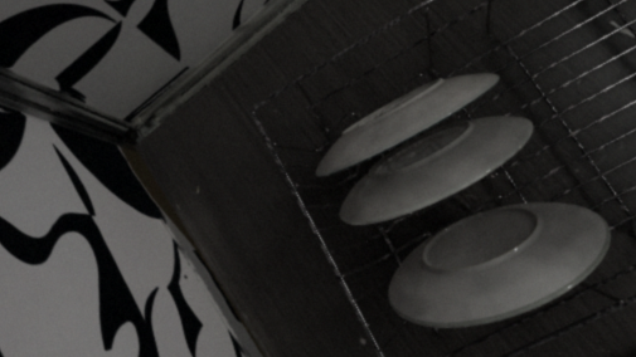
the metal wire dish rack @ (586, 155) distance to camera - 50.4cm
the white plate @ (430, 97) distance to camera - 41.2cm
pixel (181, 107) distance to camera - 64.7cm
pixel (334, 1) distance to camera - 62.1cm
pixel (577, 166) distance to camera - 53.1cm
